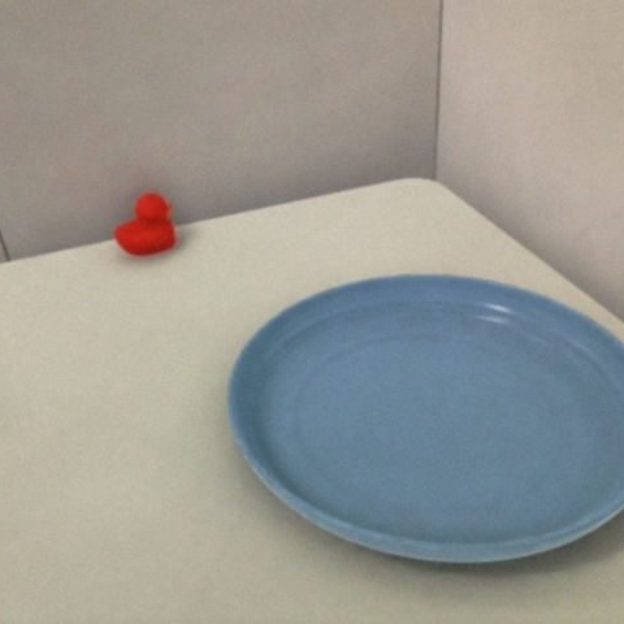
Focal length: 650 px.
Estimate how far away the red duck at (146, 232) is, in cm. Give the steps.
Actual size ≈ 5.4 cm
Opposite edges: (130, 254), (170, 202)
Apparent size = √((170 - 130)² + (254 - 202)²) = 66 px
Distance = focal length × actual size / apparent size = 650 × 5.4 / 66 = 53.2 cm
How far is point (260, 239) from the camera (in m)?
0.525
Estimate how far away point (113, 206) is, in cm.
56.1
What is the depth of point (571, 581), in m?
0.251
